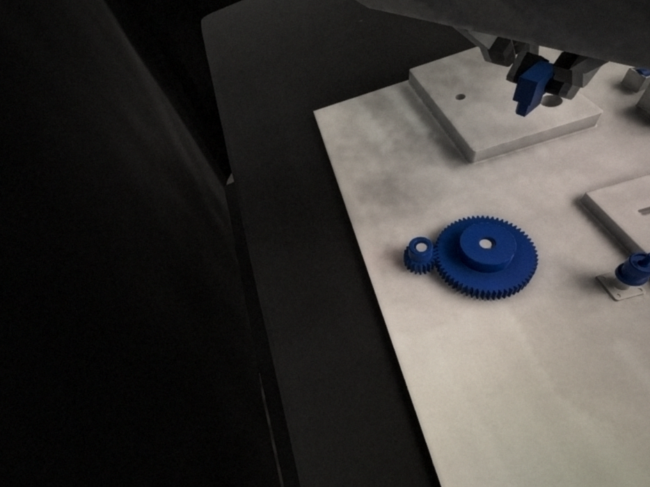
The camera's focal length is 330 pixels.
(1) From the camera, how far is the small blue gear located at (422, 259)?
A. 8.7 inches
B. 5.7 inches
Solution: A
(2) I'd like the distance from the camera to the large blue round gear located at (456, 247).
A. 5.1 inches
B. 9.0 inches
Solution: B
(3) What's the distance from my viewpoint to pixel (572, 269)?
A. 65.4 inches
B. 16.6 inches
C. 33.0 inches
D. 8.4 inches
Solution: D
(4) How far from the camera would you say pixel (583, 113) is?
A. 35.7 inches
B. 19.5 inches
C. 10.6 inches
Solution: C
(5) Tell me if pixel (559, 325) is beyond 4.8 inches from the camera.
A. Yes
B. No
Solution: A
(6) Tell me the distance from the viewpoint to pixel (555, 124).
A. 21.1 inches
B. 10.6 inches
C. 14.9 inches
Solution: B
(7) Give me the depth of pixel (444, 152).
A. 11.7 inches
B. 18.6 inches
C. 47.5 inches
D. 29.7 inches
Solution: A
